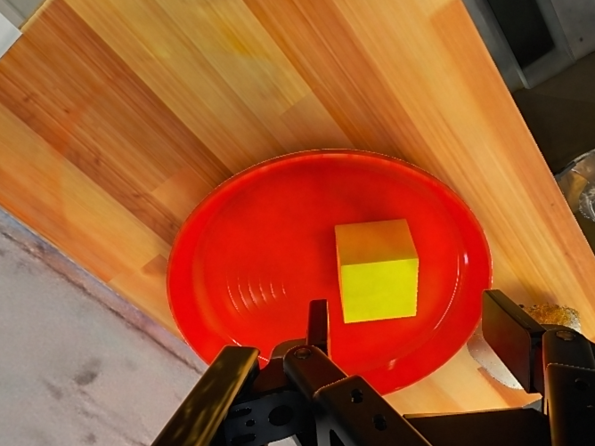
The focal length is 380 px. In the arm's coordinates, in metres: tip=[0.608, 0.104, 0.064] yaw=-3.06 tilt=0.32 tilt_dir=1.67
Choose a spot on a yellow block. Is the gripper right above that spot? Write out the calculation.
Yellow block: pixel (370, 287)
Going straight down, the gripper lands at: (388, 262)
Error right in the picture ~ -0.009 m
Error up in the picture ~ -0.014 m
Picture right, in the arm's axes = (cos(yaw), sin(yaw)) = (cos(-3.06), sin(-3.06)) = (-0.997, -0.082)
Picture up, in the arm's axes = (-sin(yaw), cos(yaw)) = (0.082, -0.997)
Move = error right * picture right + error up * picture up = -0.009 * (-0.997, -0.082) + (-0.014) * (0.082, -0.997) = (0.008, 0.015) m
New position = tip + move = (0.608, 0.104) + (0.008, 0.015) = (0.616, 0.119) m
Length of the move = sqrt(0.008**2 + 0.015**2) = 0.017 m
Lined up (within 0.02 m)? 0.017 < 0.02, so yes
